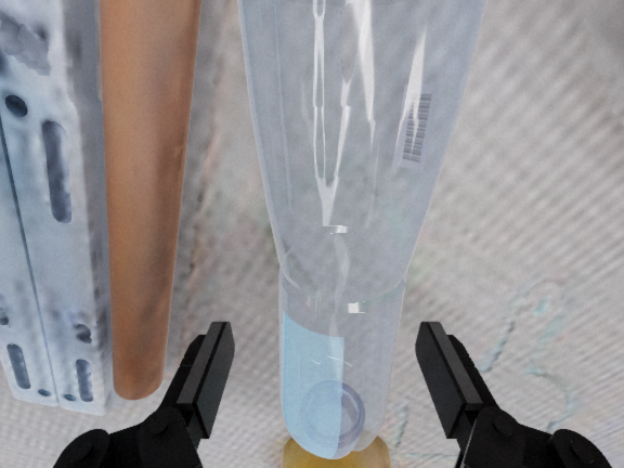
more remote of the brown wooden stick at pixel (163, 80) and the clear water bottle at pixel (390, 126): The brown wooden stick
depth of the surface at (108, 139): 10.0 cm
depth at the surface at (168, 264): 13.4 cm
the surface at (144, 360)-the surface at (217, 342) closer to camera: The surface at (217, 342)
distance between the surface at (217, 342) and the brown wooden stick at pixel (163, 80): 9.6 cm
